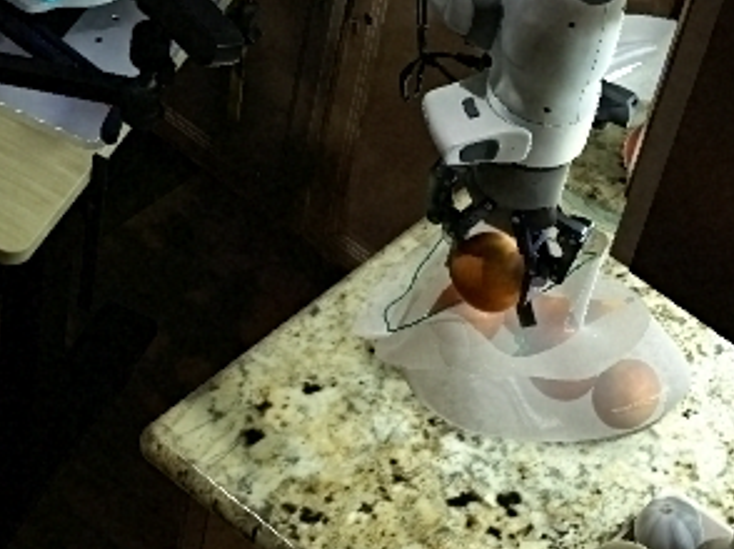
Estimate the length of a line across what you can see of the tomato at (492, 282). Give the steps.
Real span ~ 6.7 cm
Opposite edges: (470, 237), (506, 309)
Span in the image = sqrt((506 - 470)**2 + (309 - 237)**2) = 80 px
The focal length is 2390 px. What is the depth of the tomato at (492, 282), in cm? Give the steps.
Depth = focal length * real span / span in the image = 2390 * 6.7 / 80 = 200.2 cm
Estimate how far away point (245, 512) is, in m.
2.007
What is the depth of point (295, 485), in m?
2.034
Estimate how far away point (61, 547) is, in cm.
306.6
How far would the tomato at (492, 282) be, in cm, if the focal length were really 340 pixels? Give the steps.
Depth = focal length * real span / span in the image = 340 * 6.7 / 80 = 28.5 cm
